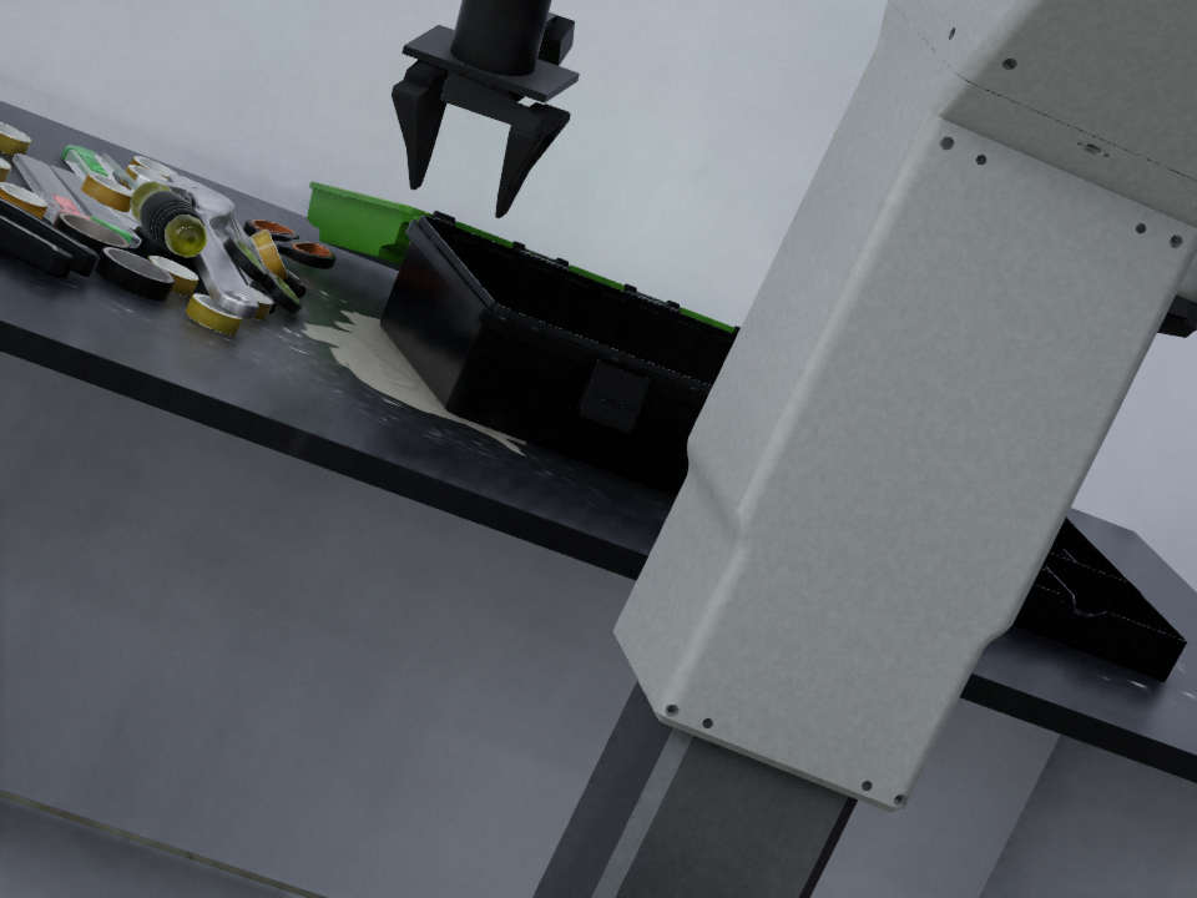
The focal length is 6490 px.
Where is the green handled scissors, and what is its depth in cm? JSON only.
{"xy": [251, 263], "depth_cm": 421.9}
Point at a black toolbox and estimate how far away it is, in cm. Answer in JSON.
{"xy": [627, 362], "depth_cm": 421.0}
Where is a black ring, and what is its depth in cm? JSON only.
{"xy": [135, 277], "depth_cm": 410.1}
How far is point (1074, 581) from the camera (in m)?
4.496
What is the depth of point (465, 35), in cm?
423.0
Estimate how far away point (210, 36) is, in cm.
450.9
